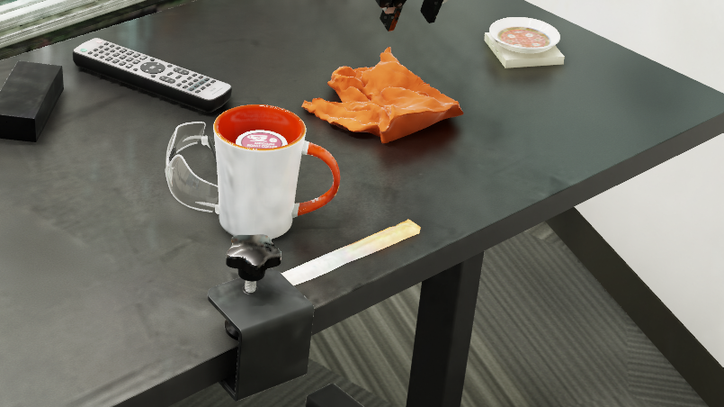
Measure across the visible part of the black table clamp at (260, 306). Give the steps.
Real span ≈ 14.3 cm
Opposite edges: (251, 235), (271, 388)
Span in pixels = √((271 - 251)² + (388 - 235)²) = 154 px
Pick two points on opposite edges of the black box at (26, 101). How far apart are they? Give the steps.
Real span ≈ 6.1 cm
Opposite edges: (1, 89), (50, 114)
Span in pixels = √((50 - 1)² + (114 - 89)²) = 55 px
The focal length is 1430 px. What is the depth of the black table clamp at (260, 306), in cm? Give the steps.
Depth = focal length · real span / span in pixels = 1430 · 14.3 / 154 = 132.8 cm
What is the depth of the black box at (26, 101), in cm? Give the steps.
Depth = focal length · real span / span in pixels = 1430 · 6.1 / 55 = 158.6 cm
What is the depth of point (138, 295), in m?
1.343
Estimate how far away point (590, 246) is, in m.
2.789
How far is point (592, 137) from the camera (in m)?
1.624
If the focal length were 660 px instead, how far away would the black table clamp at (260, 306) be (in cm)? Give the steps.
Depth = focal length · real span / span in pixels = 660 · 14.3 / 154 = 61.3 cm
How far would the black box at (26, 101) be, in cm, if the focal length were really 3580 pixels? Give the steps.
Depth = focal length · real span / span in pixels = 3580 · 6.1 / 55 = 397.1 cm
